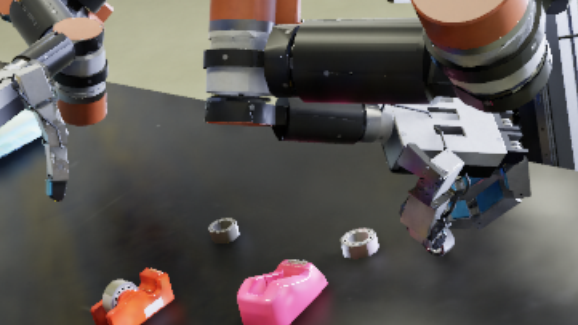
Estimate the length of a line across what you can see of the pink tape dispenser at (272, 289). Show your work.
Real size ~ 6.1 cm
Edge pixels: (258, 275), (298, 315)
Apparent size = sqrt((298 - 258)**2 + (315 - 275)**2) = 57 px
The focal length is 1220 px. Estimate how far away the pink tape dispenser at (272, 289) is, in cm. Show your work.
Distance = focal length * real size / apparent size = 1220 * 6.1 / 57 = 130.6 cm
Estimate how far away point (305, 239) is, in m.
1.45
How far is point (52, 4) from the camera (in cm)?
171.3
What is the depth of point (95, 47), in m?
1.60
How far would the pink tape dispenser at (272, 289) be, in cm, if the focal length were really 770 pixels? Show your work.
Distance = focal length * real size / apparent size = 770 * 6.1 / 57 = 82.4 cm
